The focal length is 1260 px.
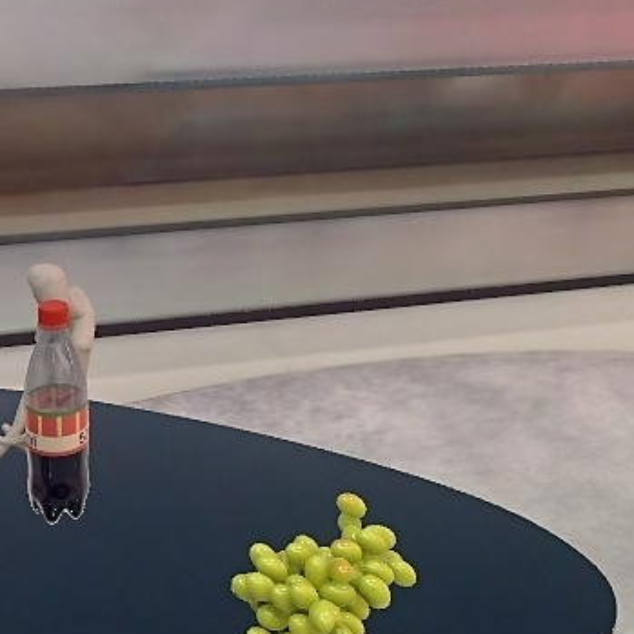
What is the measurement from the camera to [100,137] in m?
2.725

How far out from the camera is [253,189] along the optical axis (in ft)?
9.114

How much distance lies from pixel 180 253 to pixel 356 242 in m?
0.390

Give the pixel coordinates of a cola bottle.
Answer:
[57,425]

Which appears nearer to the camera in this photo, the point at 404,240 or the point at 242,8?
the point at 242,8

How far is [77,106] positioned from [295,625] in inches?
72.42

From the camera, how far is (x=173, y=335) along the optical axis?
263.5 centimetres

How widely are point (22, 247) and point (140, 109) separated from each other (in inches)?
18.04

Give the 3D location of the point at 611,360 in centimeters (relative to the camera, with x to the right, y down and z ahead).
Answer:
(59.5, 8.6, 261.6)

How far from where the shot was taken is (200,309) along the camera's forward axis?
2657 millimetres

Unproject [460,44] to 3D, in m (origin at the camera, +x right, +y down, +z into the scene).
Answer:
(0.297, -0.565, 2.618)

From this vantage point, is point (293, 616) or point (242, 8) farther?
point (242, 8)

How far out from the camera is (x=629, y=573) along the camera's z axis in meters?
1.939

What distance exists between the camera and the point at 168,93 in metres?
2.738

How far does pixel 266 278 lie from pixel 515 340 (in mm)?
539

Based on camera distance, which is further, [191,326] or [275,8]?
[191,326]

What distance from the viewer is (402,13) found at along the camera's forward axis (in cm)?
254.6

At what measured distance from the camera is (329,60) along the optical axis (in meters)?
2.532
